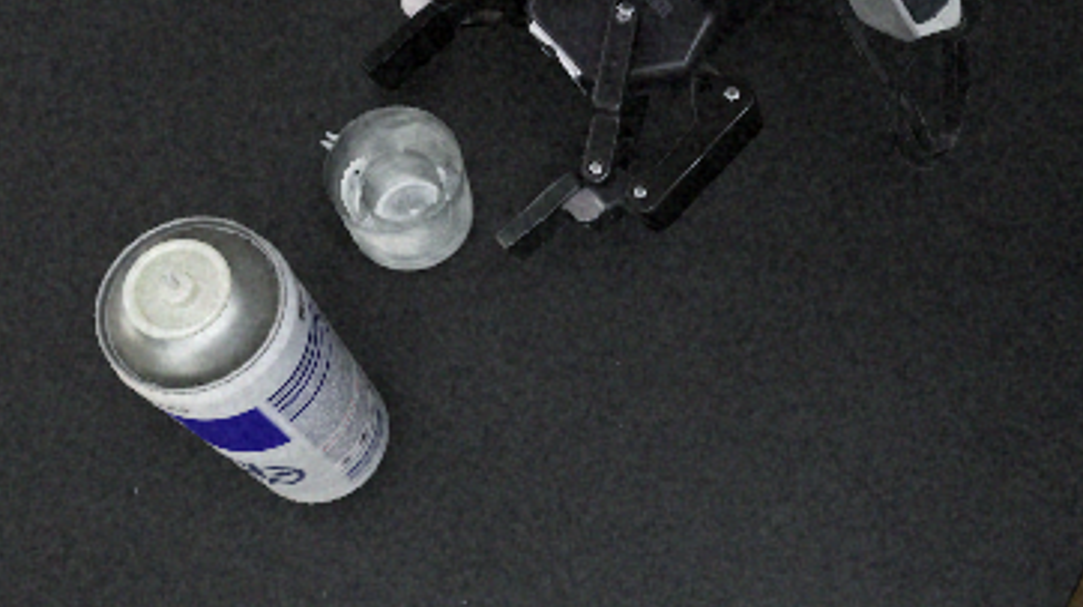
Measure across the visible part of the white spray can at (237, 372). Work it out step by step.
True size: about 5.6 cm
Endpoints: (185, 425), (312, 299)
Size in pixels = sqrt((312 - 185)^2 + (425 - 299)^2) = 179 px
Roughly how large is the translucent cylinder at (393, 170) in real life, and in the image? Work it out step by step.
True size: about 7.4 cm
Endpoints: (365, 114), (439, 262)
Size in pixels = sqrt((439 - 365)^2 + (262 - 114)^2) = 165 px
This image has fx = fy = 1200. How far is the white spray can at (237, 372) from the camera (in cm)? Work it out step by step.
Distance = focal length * true size / size in pixels = 1200 * 5.6 / 179 = 37.5 cm
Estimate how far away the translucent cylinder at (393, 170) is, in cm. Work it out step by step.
Distance = focal length * true size / size in pixels = 1200 * 7.4 / 165 = 53.8 cm
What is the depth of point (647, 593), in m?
0.495
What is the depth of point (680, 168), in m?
0.419
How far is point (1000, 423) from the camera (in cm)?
52.2
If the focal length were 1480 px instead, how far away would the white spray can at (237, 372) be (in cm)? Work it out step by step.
Distance = focal length * true size / size in pixels = 1480 * 5.6 / 179 = 46.3 cm
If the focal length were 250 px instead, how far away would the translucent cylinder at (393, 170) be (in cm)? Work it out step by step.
Distance = focal length * true size / size in pixels = 250 * 7.4 / 165 = 11.2 cm
